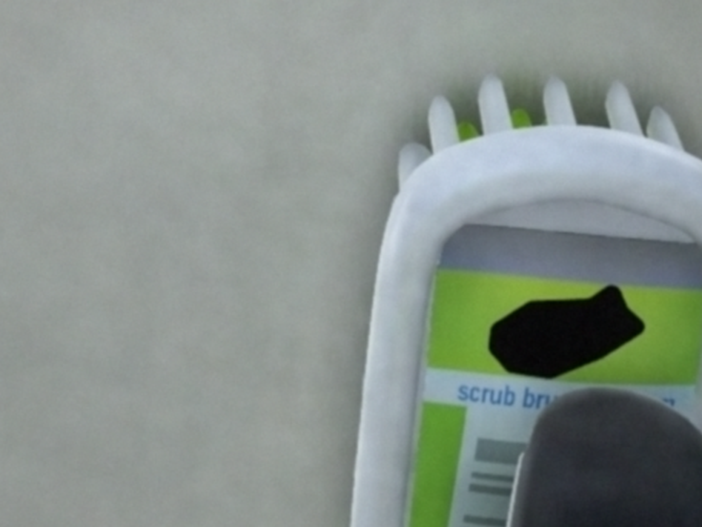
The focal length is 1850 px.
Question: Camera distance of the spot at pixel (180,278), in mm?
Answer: 223mm

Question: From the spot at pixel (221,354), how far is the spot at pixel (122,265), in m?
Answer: 0.017m

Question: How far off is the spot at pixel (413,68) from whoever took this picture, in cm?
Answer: 21.2cm

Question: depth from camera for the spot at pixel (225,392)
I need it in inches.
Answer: 9.1in

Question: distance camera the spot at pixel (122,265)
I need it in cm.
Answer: 22.2cm

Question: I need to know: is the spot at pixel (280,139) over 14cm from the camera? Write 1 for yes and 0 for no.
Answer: 1

